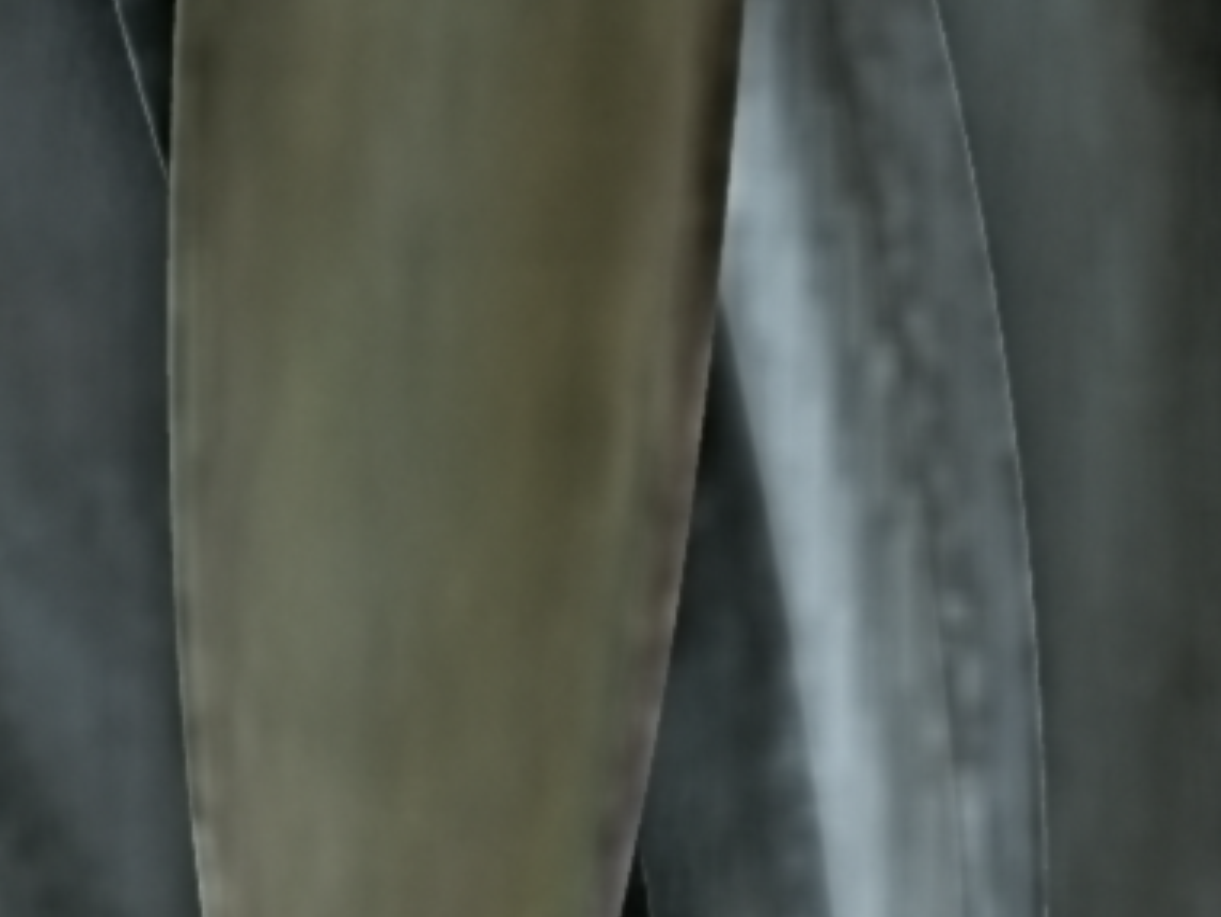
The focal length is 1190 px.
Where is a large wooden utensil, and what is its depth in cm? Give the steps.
Position in the image: (415, 431)
Endpoints: (170, 466), (691, 500)
Size in the image = √((691 − 170)² + (500 − 466)²) = 522 px
True size ≈ 2.2 cm
Distance from the camera = focal length × true size / size in the image = 1190 × 2.2 / 522 = 5.0 cm
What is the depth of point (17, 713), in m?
0.11
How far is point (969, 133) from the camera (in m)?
0.09
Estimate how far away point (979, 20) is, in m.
0.09
